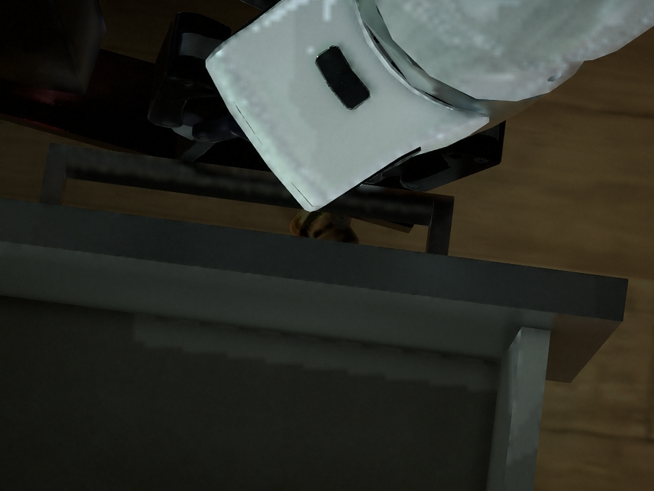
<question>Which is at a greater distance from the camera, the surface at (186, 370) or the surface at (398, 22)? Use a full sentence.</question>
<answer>Measured from the camera, the farther of the surface at (186, 370) and the surface at (398, 22) is the surface at (186, 370).</answer>
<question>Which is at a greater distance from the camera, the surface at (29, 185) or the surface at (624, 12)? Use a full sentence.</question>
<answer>Measured from the camera, the farther of the surface at (29, 185) and the surface at (624, 12) is the surface at (29, 185).</answer>
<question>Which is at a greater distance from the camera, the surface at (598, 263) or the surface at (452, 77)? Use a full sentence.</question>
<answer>Measured from the camera, the farther of the surface at (598, 263) and the surface at (452, 77) is the surface at (598, 263).</answer>
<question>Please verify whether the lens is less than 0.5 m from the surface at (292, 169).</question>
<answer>no</answer>
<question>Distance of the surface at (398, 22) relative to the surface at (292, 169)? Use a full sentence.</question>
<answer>From the surface at (292, 169) to the surface at (398, 22) it is 0.059 m.</answer>
